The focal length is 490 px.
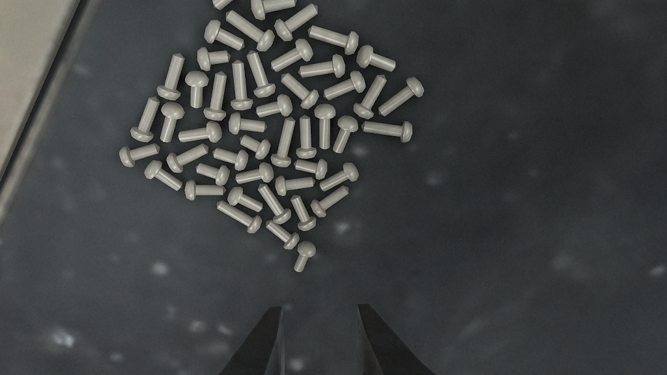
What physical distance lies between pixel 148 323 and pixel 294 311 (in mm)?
39

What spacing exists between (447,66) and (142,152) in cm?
6.9

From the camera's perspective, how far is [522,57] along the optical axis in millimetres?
105

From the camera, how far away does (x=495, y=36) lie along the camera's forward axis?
0.103 meters

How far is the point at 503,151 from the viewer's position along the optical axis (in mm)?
115

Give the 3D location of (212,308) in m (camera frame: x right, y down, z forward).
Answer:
(-0.032, 0.032, 0.131)

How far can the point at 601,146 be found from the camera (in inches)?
4.55

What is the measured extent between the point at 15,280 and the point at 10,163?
3.3 cm

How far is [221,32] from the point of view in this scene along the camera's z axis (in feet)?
0.315

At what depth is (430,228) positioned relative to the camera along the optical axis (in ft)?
0.404

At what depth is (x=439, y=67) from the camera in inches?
4.13

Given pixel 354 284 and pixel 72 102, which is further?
pixel 354 284

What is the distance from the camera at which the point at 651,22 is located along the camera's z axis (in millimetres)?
103

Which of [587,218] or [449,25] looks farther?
[587,218]

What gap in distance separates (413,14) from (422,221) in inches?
1.95

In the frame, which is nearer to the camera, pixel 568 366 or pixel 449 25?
pixel 449 25

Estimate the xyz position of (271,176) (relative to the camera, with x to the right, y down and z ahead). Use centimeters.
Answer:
(-1.4, -0.3, 11.0)
